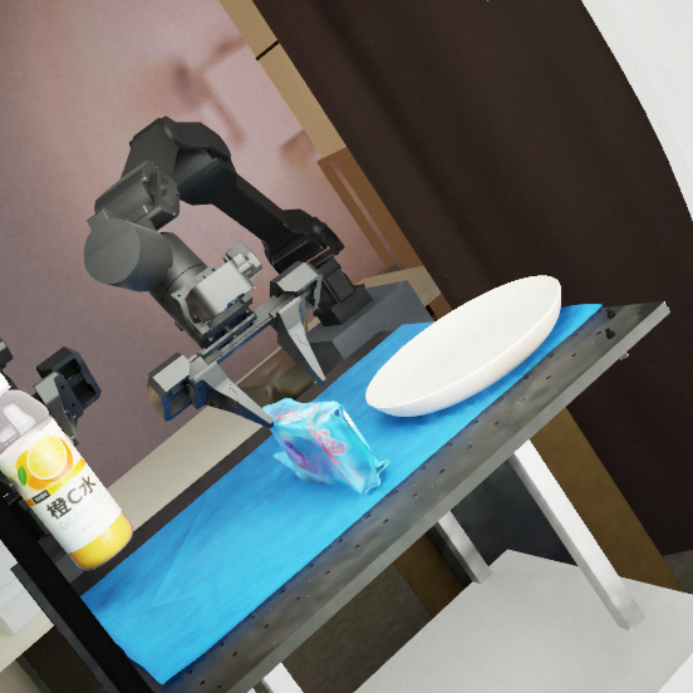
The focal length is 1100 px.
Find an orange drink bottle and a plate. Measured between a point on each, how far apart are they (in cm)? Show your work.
Orange drink bottle: pixel (30, 471), depth ~ 97.4 cm
Plate: pixel (423, 377), depth ~ 105.7 cm
Gap in the image plane ~ 37.0 cm
Depth gap = 105.7 - 97.4 = 8.3 cm
Straight-line distance = sqrt(gap in the image plane**2 + depth gap**2) = sqrt(37.0**2 + 8.3**2) = 37.9 cm
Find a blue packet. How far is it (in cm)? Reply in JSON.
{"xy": [345, 456], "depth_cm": 89.4}
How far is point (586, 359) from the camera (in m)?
0.86
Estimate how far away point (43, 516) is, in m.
0.99
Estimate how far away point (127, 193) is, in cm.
102.4
